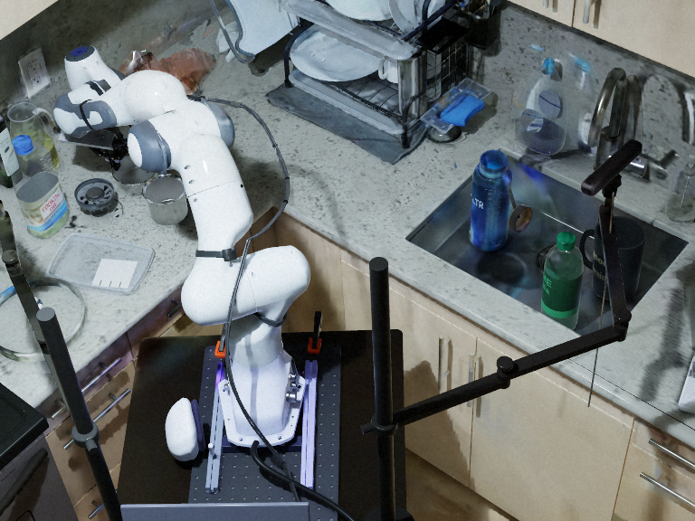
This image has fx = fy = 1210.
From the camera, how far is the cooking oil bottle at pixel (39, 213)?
Maybe 9.2 ft.
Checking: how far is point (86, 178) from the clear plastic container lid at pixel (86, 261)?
Around 0.9 ft, point to point.
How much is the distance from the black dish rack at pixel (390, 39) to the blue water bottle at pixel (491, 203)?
Close to 1.5 ft.
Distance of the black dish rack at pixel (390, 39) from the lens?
It's roughly 9.5 ft from the lens.
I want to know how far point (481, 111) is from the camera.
10.2 ft from the camera.
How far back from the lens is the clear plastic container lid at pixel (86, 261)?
Roughly 9.2 ft from the viewpoint.
